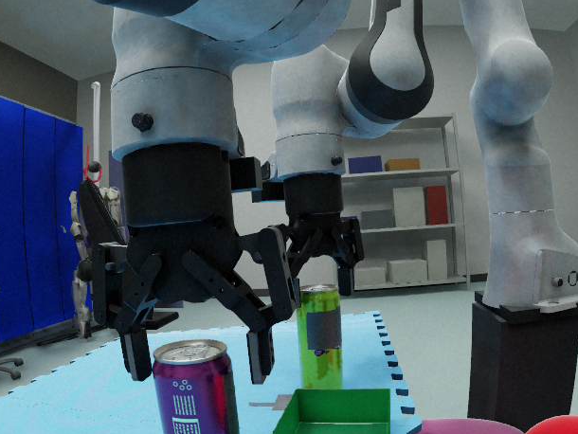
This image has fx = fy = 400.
Input: Give me the range from the camera to the spot at pixel (533, 61). Report lengths in centimeters.
Output: 43.7 centimeters
Input: From where this photo was taken, how far away is the spot at pixel (134, 12) in centimeters?
Output: 22.9 centimeters
Input: As seen in the photo, which lies farther from the camera: the spot at pixel (254, 186) or the spot at pixel (300, 193)?
Output: the spot at pixel (300, 193)
